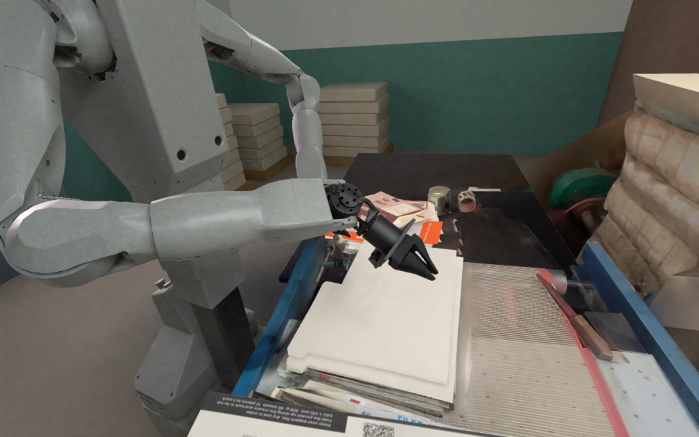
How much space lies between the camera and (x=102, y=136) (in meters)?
0.831

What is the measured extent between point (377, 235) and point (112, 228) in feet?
1.326

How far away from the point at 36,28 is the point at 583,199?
246.3 centimetres

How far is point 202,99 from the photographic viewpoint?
2.671 ft

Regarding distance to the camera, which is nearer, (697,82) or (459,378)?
(459,378)

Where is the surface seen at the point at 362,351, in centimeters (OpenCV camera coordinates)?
(2.9, 30.6, 76.7)

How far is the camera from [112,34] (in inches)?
25.88

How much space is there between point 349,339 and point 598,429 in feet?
1.662

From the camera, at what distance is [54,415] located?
4.992ft

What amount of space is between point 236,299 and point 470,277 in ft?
2.557

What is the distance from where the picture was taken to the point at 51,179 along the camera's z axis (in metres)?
0.524

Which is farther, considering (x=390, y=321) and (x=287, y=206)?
(x=390, y=321)

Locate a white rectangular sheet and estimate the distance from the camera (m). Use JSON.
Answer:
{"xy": [420, 386], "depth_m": 0.687}

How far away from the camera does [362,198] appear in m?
0.607

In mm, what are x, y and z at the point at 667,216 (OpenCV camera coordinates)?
(1180, -9, 1242)

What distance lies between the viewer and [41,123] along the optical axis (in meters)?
0.507

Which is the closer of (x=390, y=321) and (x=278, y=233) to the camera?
(x=278, y=233)

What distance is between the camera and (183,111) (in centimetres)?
77.2
